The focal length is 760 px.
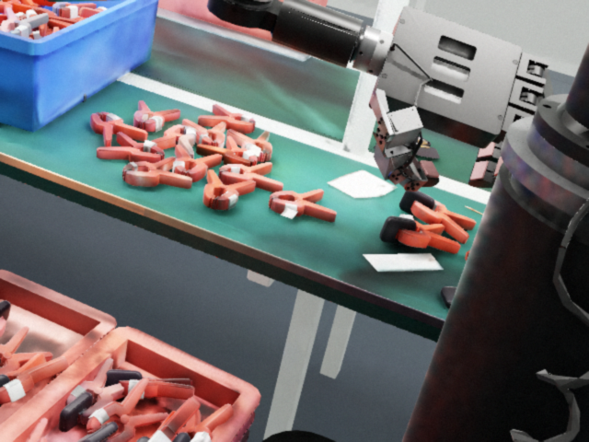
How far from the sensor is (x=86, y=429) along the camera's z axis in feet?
2.555

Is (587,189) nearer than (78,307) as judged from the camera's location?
Yes

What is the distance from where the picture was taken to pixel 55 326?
924 millimetres

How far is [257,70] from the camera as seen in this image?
135.0 centimetres

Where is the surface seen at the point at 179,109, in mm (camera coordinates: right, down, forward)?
(-174, -168, 1138)

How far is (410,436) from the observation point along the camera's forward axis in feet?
2.174

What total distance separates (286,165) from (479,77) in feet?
1.135

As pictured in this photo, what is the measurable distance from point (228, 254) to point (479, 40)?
0.356 m

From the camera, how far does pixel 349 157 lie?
3.608 ft

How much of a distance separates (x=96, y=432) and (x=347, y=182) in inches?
18.28

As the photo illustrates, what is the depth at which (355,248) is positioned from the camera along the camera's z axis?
0.884 metres

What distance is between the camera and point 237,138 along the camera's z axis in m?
1.058

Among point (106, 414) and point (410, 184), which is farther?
point (410, 184)

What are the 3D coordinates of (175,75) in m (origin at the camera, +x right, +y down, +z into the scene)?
(-0.198, -0.242, 1.254)

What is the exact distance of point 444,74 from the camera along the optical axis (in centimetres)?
76.8

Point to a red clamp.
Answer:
[461,222]

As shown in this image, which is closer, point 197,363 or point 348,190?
point 197,363

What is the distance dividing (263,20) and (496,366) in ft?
1.359
